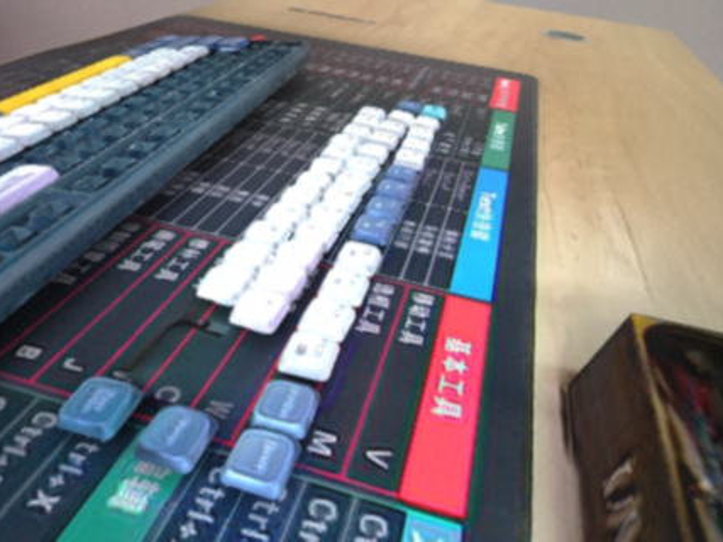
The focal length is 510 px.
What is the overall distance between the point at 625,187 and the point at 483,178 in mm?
95

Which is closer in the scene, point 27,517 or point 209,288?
point 27,517

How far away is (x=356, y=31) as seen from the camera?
23.44 inches

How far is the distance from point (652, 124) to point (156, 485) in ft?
1.48

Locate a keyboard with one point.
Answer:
(115, 151)

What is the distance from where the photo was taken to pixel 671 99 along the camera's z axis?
490 mm

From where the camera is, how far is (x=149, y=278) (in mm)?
207

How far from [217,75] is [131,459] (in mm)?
269

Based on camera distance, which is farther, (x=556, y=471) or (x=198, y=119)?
(x=198, y=119)

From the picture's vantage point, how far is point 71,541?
126 millimetres

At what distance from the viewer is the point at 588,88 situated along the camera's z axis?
49.1 cm

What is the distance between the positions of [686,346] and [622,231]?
14.9 cm

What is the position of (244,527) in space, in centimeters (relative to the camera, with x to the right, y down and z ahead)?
(-3.0, 6.6, 13.1)

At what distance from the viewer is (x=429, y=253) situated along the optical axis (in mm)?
238

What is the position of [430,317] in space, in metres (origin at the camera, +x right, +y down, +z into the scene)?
(0.028, 0.019, 0.202)

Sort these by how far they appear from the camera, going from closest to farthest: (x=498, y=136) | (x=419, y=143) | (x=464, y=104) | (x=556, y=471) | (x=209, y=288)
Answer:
(x=556, y=471)
(x=209, y=288)
(x=419, y=143)
(x=498, y=136)
(x=464, y=104)

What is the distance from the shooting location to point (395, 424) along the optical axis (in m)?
0.16

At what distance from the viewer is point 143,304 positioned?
0.20 metres

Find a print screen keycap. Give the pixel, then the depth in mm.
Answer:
[286, 405], 149 mm
